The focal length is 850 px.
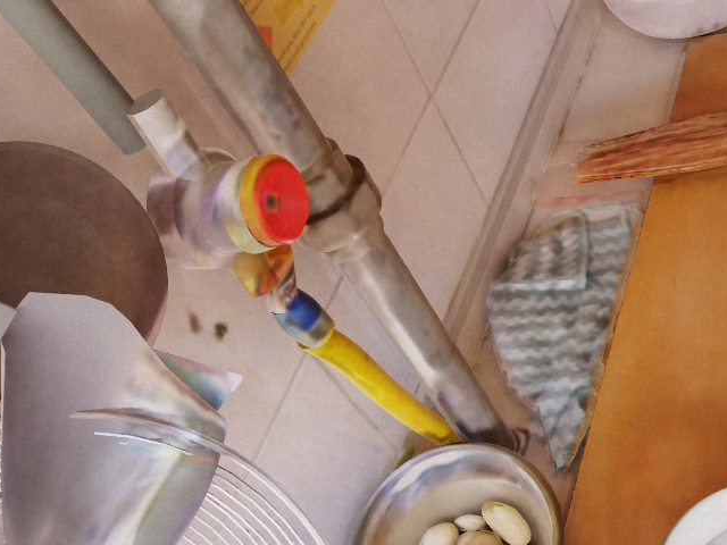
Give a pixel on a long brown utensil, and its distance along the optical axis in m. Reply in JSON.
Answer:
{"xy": [716, 137], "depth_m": 0.708}

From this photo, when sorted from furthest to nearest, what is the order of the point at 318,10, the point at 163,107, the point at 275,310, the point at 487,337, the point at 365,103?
the point at 487,337, the point at 365,103, the point at 318,10, the point at 275,310, the point at 163,107

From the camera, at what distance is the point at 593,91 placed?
903mm

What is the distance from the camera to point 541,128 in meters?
0.847

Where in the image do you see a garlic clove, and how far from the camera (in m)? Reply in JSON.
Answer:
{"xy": [503, 526], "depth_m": 0.598}

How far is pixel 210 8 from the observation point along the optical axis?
1.278 ft

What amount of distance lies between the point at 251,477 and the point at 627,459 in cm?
26.1

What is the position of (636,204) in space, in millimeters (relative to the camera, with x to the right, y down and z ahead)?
(247, -61, 772)

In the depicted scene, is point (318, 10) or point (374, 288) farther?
point (318, 10)

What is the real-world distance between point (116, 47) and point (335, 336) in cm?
19.3

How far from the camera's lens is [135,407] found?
0.910ft

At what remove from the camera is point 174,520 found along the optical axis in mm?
284

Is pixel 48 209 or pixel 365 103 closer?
pixel 48 209

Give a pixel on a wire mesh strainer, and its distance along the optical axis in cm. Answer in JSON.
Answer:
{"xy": [301, 514], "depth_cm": 28.9}

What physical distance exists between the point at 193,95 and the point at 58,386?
10.16 inches

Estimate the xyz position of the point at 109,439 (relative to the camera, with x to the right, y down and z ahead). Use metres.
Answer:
(-0.084, 0.056, 0.280)

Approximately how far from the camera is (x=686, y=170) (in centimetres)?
72.2

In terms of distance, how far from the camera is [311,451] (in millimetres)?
573

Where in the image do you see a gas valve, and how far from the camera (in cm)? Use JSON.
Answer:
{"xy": [261, 227], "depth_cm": 35.8}

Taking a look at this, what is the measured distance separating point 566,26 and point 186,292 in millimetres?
618

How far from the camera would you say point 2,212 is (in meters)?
0.350
